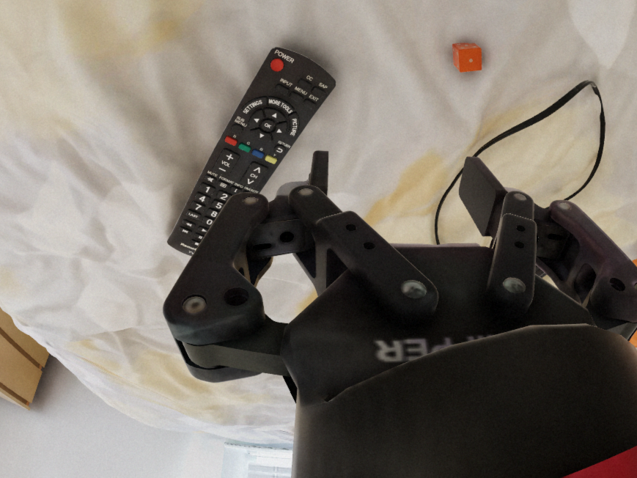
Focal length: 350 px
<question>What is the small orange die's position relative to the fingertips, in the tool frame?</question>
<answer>My fingers reach the small orange die once I move 5.9 cm to the right, 4.6 cm up and 6.7 cm forward.</answer>
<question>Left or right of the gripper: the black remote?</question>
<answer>The side of the gripper that the black remote is on is the left.</answer>
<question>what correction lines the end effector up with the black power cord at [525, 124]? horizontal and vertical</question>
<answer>The gripper is lined up with the black power cord at [525, 124] once it moves 10.5 cm to the right and 0.7 cm up.</answer>
